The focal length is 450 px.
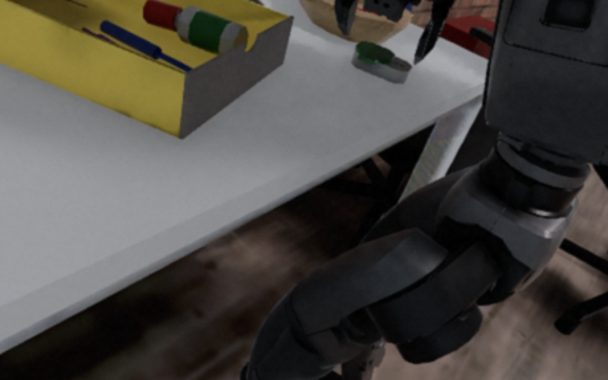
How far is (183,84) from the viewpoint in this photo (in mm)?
296

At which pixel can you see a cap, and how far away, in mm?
[162,9], 435 mm

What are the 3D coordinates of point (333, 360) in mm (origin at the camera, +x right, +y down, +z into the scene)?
(31, 183, 483)

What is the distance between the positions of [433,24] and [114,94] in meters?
0.29

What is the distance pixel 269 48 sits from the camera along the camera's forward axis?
0.42 m

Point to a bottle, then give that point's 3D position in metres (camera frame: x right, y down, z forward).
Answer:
(212, 29), at (-0.084, -0.147, 0.422)

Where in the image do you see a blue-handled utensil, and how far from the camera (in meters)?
(105, 28), 0.408 meters

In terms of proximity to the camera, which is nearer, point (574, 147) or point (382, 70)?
point (574, 147)

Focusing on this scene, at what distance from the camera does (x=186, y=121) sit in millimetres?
314

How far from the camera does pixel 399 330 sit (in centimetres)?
40.0

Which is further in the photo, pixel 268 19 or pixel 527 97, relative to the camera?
pixel 268 19

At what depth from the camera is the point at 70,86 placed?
32.9 cm

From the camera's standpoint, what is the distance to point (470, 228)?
0.43 metres

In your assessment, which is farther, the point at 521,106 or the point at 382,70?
the point at 382,70

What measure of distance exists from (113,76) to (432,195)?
1.417 feet

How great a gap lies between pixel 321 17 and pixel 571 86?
353 mm

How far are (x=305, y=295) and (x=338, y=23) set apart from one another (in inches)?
11.46

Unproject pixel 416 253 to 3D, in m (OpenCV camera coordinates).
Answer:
(0.100, 0.057, 0.401)

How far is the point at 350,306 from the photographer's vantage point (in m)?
0.43

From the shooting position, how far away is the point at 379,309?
0.41 meters
